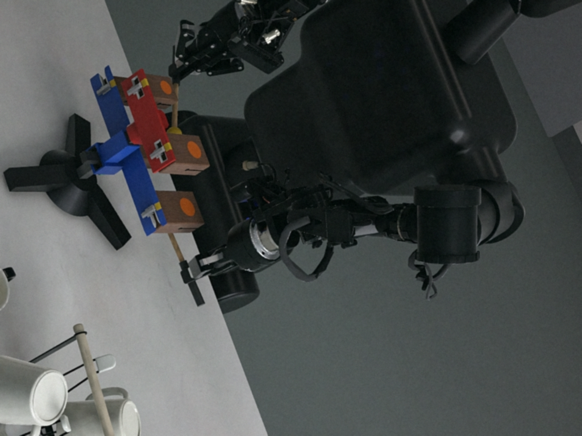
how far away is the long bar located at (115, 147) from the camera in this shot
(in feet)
About 6.7 ft

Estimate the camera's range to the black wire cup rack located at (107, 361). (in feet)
About 5.9 ft

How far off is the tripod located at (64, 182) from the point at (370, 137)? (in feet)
About 1.5 ft

